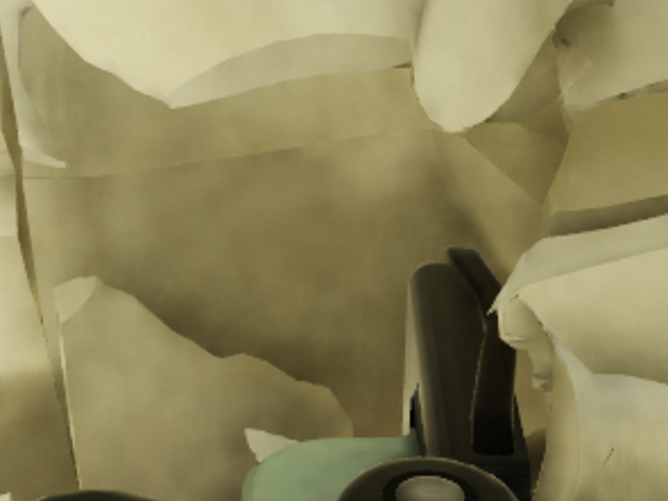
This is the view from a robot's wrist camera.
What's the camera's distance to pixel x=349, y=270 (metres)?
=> 0.185 metres
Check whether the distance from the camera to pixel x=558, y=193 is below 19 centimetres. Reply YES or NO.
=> YES
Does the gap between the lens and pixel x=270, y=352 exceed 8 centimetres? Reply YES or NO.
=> YES
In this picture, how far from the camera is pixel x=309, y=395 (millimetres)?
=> 172 millimetres
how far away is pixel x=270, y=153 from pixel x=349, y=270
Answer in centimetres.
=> 1.5 centimetres
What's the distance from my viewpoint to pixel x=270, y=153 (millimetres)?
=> 179 millimetres
